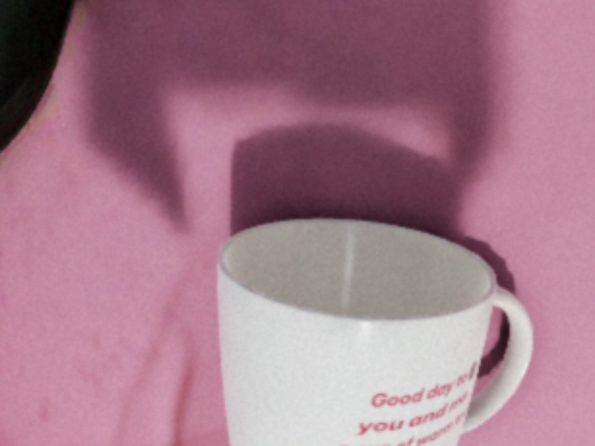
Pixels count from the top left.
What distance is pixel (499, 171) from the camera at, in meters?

Looks like 0.191 meters.

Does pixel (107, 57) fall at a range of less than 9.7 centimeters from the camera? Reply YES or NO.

NO

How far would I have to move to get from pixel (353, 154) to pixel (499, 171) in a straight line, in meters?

Somewhere around 0.054 meters.

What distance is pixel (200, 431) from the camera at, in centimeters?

22.8 centimeters.

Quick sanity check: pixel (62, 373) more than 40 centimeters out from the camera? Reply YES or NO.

NO

